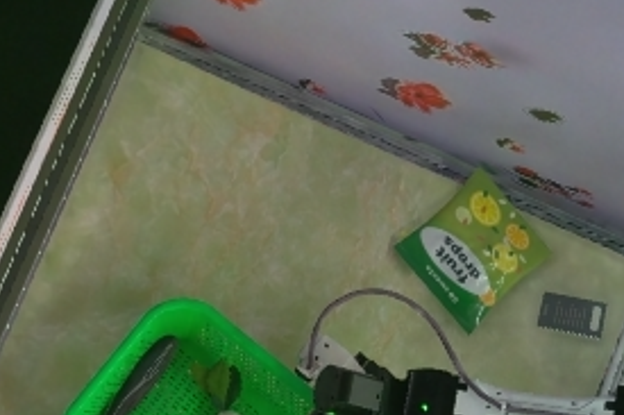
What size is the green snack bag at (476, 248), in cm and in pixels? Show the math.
Real size ≈ 15.1 cm
Opposite edges: (431, 290), (517, 211)
Size in pixels = sqrt((517 - 431)^2 + (290 - 211)^2) = 117 px
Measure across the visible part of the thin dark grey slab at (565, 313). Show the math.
Real size ≈ 8.1 cm
Opposite edges: (540, 308), (603, 321)
Size in pixels = sqrt((603 - 540)^2 + (321 - 308)^2) = 64 px
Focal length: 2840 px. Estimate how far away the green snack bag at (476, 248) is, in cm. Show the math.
Distance from the camera = focal length * real size / size in pixels = 2840 * 15.1 / 117 = 366.5 cm
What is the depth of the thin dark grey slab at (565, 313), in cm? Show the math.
Distance from the camera = focal length * real size / size in pixels = 2840 * 8.1 / 64 = 359.4 cm
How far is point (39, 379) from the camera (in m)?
3.508
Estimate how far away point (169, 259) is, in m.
3.549
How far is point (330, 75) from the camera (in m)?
3.546
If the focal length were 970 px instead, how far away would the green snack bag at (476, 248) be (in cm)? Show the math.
Distance from the camera = focal length * real size / size in pixels = 970 * 15.1 / 117 = 125.2 cm
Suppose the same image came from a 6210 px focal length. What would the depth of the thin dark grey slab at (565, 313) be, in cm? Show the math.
Distance from the camera = focal length * real size / size in pixels = 6210 * 8.1 / 64 = 786.0 cm
